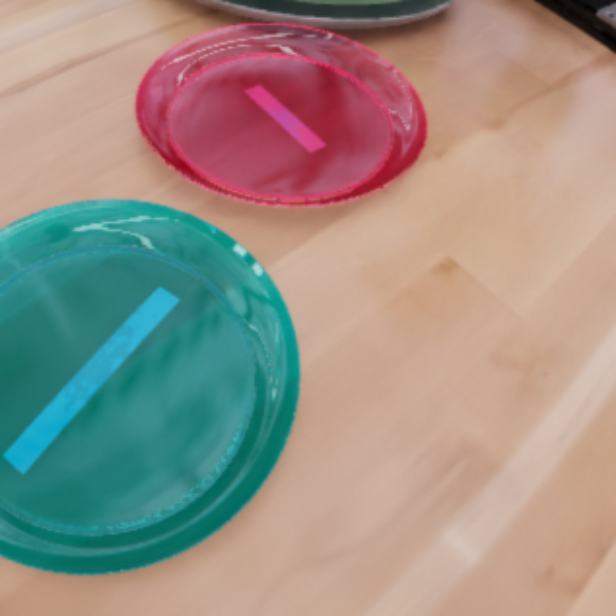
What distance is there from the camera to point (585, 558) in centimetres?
20.4

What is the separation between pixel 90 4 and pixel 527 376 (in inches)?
14.46

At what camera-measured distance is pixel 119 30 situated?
0.35 meters

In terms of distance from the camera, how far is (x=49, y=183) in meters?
0.27

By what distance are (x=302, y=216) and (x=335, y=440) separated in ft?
0.36

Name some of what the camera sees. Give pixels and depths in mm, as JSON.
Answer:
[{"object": "teal clear plate", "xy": [37, 434], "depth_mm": 203}]

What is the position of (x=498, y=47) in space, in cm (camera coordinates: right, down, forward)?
(14.0, -19.2, 39.5)

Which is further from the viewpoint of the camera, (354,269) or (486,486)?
(354,269)

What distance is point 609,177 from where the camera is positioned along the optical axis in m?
0.33

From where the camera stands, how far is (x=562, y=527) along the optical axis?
0.21 metres

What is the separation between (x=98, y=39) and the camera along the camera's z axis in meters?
0.34

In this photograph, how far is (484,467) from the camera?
0.727 feet

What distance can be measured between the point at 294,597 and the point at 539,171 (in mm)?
263

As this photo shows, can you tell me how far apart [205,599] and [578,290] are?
0.22 m

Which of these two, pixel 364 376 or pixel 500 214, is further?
pixel 500 214

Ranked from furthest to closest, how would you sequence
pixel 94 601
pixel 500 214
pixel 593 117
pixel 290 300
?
pixel 593 117
pixel 500 214
pixel 290 300
pixel 94 601

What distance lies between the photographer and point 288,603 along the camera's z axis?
0.611 feet

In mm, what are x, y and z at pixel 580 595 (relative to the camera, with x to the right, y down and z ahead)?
(104, 112, 195)
